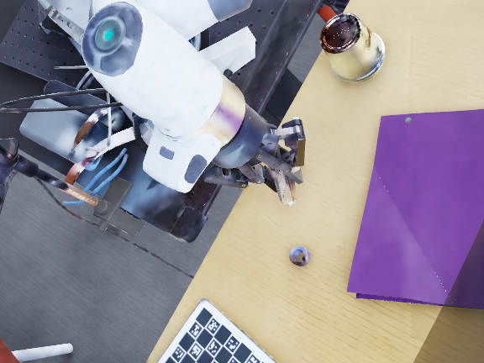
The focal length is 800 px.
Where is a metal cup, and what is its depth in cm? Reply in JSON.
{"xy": [353, 60], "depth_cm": 101.1}
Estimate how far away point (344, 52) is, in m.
1.00
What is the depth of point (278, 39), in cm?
115.9
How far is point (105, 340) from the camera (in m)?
2.12
